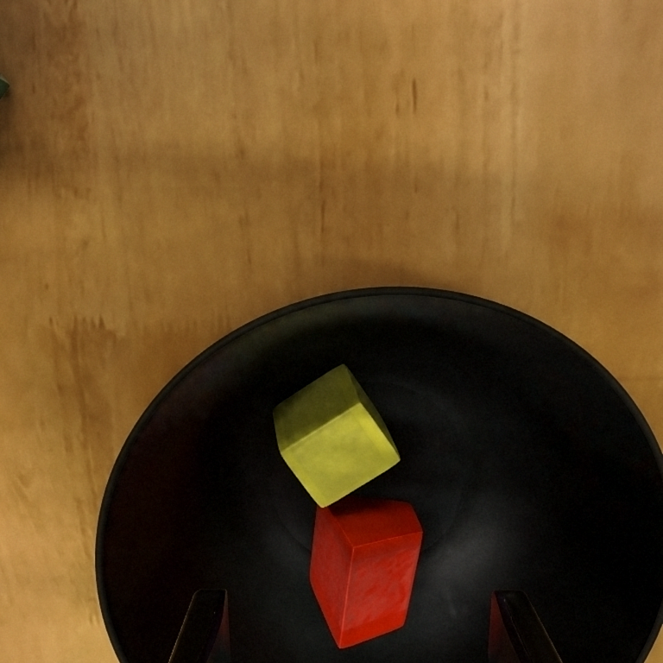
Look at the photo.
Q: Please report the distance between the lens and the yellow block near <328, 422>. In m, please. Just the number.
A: 0.184
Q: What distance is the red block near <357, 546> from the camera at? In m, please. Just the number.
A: 0.184
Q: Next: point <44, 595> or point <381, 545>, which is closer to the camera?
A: point <381, 545>
